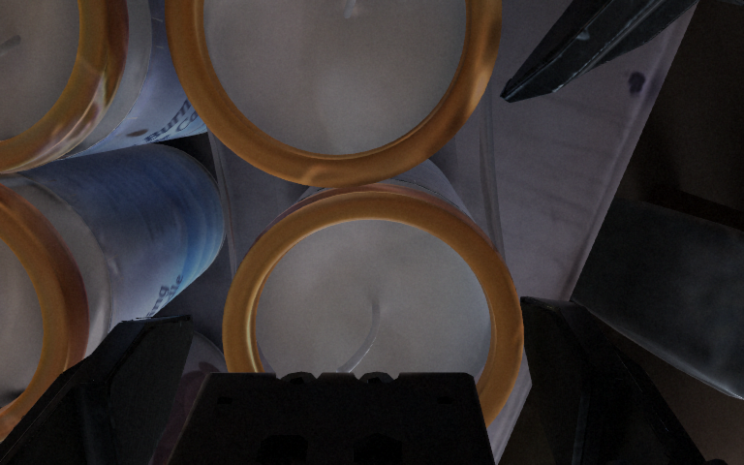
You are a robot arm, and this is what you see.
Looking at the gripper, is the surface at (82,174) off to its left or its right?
left
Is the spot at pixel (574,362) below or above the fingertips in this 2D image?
below
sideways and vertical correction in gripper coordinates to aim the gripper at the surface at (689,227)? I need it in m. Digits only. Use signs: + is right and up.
0.205, -0.060
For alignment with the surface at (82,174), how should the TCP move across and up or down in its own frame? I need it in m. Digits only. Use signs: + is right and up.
-0.081, 0.027
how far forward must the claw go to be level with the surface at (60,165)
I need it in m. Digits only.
0.032
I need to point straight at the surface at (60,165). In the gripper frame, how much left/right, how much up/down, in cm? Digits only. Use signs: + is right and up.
-8.7, 3.0
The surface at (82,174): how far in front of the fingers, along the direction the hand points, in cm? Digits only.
3.2
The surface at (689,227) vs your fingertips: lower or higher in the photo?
higher
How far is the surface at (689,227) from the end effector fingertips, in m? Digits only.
0.310
